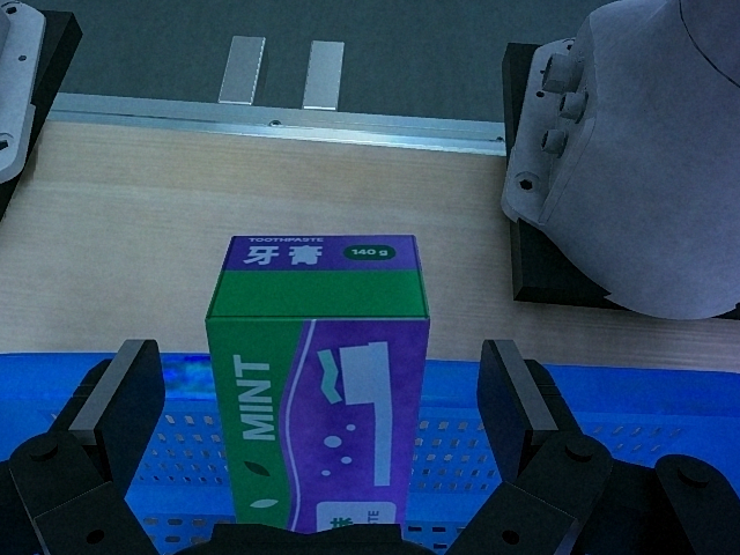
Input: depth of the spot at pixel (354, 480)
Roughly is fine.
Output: 17 centimetres.
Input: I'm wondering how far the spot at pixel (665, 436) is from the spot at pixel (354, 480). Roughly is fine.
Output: 14 centimetres.
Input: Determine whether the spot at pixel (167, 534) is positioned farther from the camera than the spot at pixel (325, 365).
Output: Yes.
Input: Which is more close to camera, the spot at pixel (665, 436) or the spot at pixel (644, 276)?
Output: The spot at pixel (665, 436).
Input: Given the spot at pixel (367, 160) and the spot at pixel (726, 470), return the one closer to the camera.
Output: The spot at pixel (726, 470).
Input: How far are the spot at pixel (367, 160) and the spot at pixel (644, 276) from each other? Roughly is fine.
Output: 19 centimetres.
